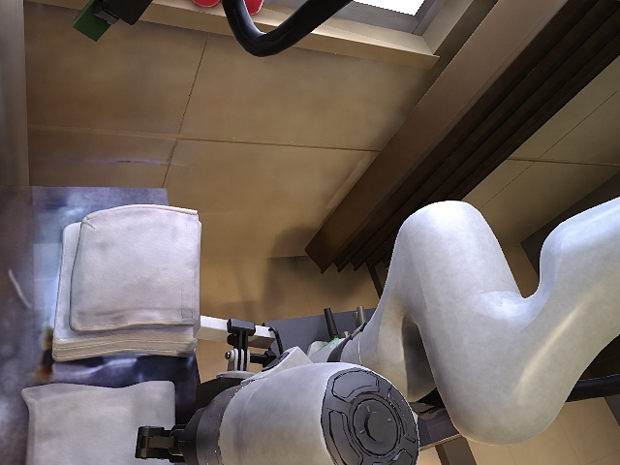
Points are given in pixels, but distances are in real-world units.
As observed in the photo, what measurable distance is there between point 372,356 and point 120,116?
71.1 centimetres

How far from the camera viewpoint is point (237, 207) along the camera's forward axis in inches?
55.20

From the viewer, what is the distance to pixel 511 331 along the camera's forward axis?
447 mm

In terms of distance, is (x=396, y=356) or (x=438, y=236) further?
(x=396, y=356)

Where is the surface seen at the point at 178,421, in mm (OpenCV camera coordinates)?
(-180, 260, 685)

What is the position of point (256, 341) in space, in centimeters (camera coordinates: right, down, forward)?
(-5.4, 11.0, 50.4)

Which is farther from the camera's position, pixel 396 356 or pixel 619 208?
pixel 396 356

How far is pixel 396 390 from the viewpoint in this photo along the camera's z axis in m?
0.316

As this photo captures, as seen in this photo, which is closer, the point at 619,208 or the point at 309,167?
the point at 619,208

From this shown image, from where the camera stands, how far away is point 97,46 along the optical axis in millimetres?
843

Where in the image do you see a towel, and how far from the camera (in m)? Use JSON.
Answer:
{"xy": [152, 256], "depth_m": 0.697}

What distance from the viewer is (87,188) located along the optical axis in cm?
81.8

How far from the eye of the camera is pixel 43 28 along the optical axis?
2.584 ft

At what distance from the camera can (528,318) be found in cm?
44.5

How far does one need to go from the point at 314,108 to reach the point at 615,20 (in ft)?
2.063

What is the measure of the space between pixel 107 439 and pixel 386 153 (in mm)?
919

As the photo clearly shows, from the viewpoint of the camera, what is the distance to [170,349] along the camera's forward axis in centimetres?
70.8

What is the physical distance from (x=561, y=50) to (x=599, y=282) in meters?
0.776
